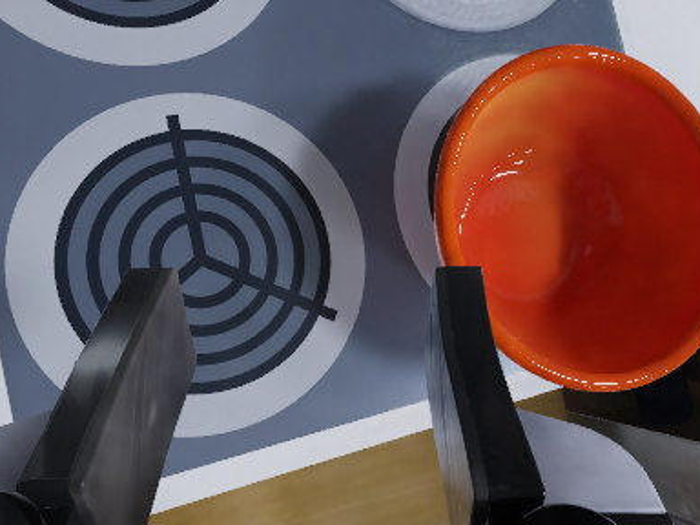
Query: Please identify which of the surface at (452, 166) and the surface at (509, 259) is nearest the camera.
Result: the surface at (452, 166)
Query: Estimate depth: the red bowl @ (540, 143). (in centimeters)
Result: roughly 22.8 cm
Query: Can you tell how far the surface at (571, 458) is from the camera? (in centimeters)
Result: roughly 6.3 cm
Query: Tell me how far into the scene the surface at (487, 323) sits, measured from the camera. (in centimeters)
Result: roughly 7.6 cm
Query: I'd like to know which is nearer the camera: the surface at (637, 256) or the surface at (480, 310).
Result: the surface at (480, 310)
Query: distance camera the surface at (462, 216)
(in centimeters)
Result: roughly 22.4 cm
